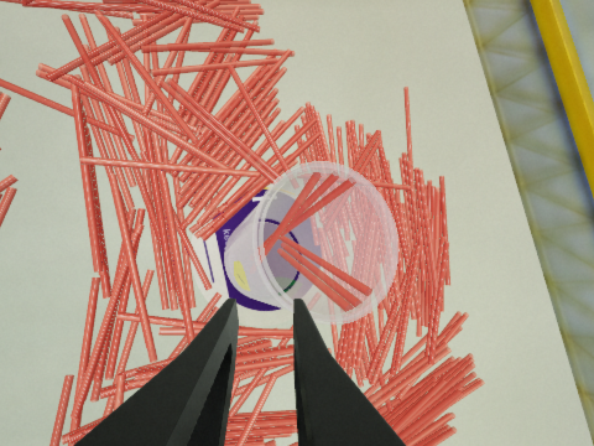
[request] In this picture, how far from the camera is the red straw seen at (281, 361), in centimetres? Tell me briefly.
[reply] Its depth is about 26.0 centimeters.
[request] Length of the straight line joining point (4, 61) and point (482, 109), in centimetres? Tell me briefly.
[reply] Just about 53.8 centimeters.
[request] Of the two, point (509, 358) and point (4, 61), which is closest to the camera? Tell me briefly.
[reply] Pretty sure it's point (4, 61).
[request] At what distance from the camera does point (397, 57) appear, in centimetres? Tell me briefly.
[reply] About 41.8 centimeters from the camera.
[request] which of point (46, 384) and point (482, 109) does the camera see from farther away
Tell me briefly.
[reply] Farther: point (482, 109)
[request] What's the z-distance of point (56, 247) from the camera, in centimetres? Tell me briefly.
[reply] 23.4 centimeters.
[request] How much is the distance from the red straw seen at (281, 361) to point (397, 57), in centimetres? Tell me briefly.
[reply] Straight line: 38.6 centimeters.
